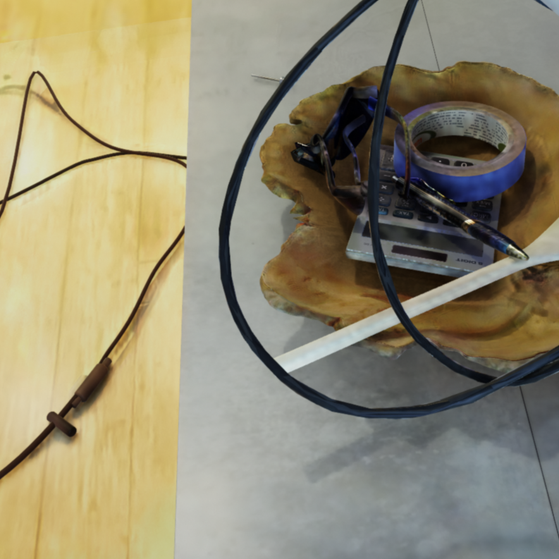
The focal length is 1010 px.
Question: Which is at a greater distance from the camera, the dark sunglasses at (363, 104) or the spot at (386, 532)?
Answer: The dark sunglasses at (363, 104)

Question: Does the blue tape roll at (450, 178) sit beyond the 130 centimetres mark from the camera? Return a boolean.
Answer: False

Question: Distance of the dark pen at (444, 207) from the lens?
Answer: 69.4 centimetres

